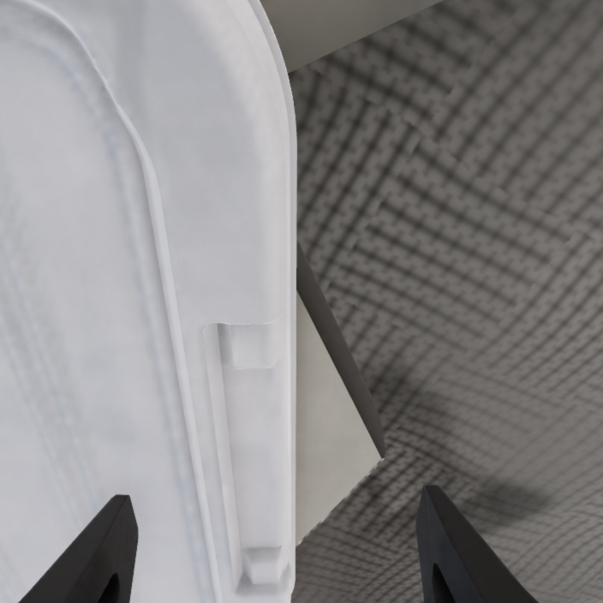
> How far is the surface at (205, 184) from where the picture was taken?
I'd say 8.2 centimeters.
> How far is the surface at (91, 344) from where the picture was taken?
I'd say 10.9 centimeters.
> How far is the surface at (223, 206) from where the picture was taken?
I'd say 8.4 centimeters.
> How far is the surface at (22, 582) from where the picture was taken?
I'd say 15.7 centimeters.
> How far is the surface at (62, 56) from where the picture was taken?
I'd say 7.9 centimeters.
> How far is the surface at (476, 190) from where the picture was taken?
I'd say 40.8 centimeters.
